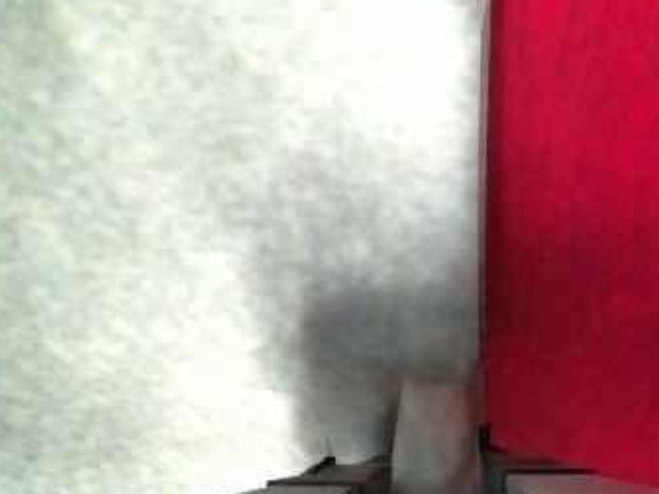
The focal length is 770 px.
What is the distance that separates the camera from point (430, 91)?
10.9 cm

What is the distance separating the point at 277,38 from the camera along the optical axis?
0.11 meters

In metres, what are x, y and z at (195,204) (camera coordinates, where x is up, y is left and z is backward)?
(0.007, 0.020, -0.125)

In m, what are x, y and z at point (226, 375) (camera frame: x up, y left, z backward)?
(-0.022, 0.017, -0.140)

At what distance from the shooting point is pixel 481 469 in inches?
4.61

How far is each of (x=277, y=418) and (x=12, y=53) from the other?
7.1cm

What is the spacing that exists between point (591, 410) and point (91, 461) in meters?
0.10

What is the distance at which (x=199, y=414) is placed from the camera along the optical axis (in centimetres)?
14.7

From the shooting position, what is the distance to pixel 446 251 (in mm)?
118

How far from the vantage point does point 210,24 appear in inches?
4.34

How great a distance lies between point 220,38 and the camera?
0.11 m

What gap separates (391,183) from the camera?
116mm

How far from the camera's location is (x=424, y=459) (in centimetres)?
11.4

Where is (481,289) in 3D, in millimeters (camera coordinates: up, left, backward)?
(-7, -24, -119)

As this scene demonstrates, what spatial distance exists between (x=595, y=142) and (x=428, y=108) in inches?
1.10

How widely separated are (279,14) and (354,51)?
1.1 centimetres

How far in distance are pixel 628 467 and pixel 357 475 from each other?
72 mm
